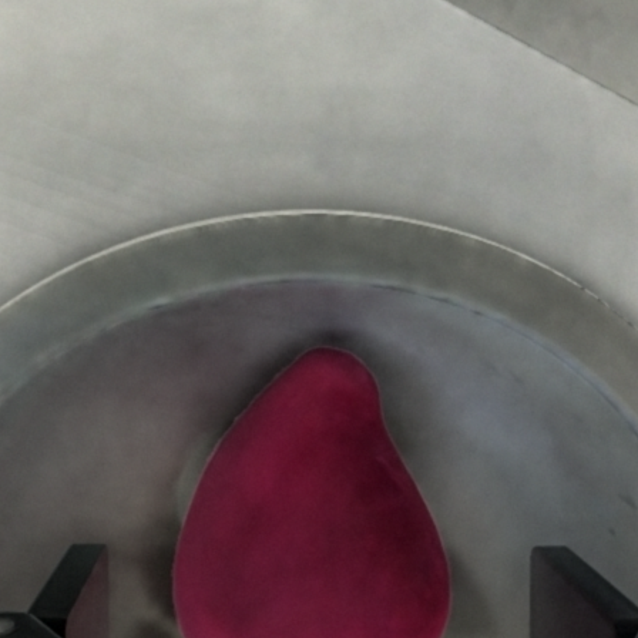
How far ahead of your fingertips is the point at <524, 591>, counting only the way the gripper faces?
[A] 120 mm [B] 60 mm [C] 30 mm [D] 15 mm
[C] 30 mm
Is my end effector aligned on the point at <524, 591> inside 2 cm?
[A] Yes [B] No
[B] No
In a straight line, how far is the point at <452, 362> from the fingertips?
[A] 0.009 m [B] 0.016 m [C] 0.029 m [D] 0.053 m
[D] 0.053 m
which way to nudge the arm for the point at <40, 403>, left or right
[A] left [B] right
[A] left
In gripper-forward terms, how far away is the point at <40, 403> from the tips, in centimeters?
0.5 cm
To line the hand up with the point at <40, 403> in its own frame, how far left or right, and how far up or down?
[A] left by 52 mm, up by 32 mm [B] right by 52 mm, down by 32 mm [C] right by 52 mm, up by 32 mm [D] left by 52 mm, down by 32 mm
[A] left by 52 mm, up by 32 mm
